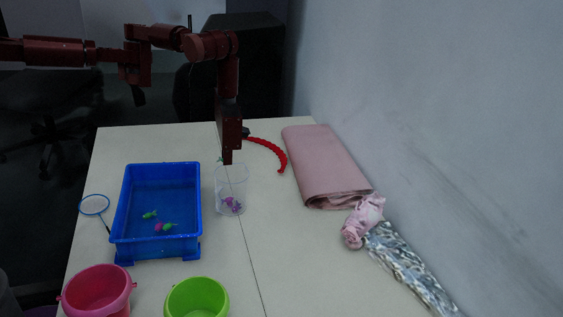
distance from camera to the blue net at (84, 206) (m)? 1.031 m
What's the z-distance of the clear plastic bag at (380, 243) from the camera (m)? 0.987 m
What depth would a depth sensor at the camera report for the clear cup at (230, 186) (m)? 0.990 m
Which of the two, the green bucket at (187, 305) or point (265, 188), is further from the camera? Point (265, 188)
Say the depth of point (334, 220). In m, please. 1.072 m
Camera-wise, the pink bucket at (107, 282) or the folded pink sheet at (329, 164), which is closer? The pink bucket
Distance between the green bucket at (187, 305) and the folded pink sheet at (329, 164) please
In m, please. 0.621 m
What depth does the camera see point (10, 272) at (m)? 1.687 m
